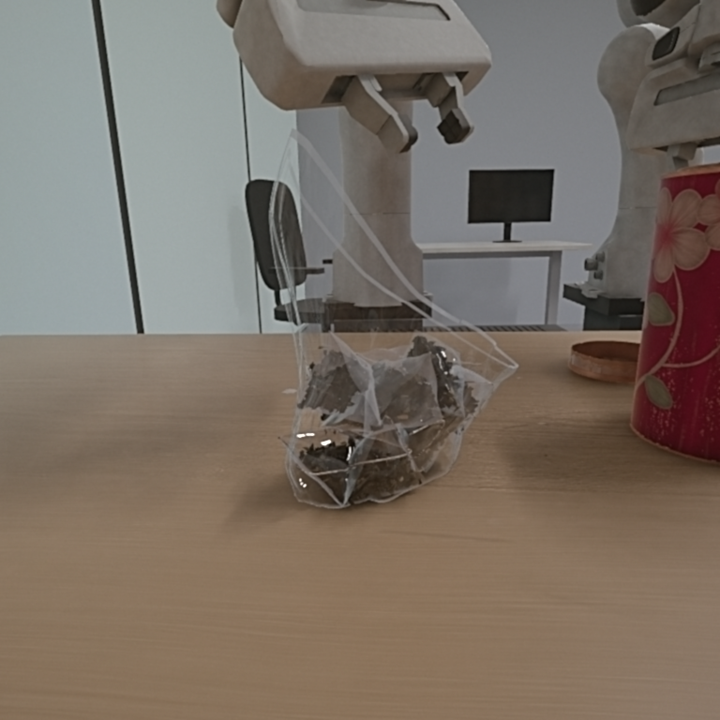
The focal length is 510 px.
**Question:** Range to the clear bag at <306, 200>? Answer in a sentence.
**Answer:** The clear bag at <306, 200> appears at a camera distance of 25cm.

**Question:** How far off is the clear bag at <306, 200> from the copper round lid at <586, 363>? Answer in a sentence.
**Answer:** The clear bag at <306, 200> lies at a distance from the copper round lid at <586, 363> of about 34cm.

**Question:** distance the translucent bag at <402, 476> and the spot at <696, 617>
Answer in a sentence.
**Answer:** The spot at <696, 617> lies at a distance from the translucent bag at <402, 476> of about 14cm.

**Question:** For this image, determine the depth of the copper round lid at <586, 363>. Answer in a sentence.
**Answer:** The copper round lid at <586, 363> appears at a camera distance of 48cm.

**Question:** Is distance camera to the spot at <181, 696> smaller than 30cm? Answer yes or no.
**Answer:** Yes

